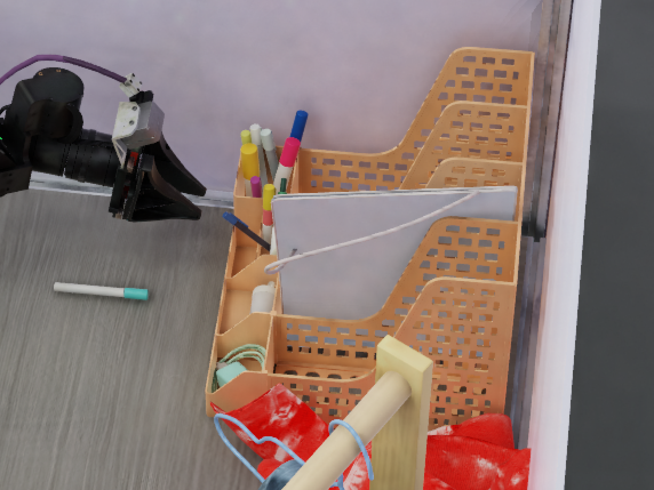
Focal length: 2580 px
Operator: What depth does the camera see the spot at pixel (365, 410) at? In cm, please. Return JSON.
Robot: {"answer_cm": 211}
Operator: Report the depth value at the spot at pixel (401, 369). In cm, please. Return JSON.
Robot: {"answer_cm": 212}
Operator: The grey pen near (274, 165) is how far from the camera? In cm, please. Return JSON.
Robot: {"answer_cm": 294}
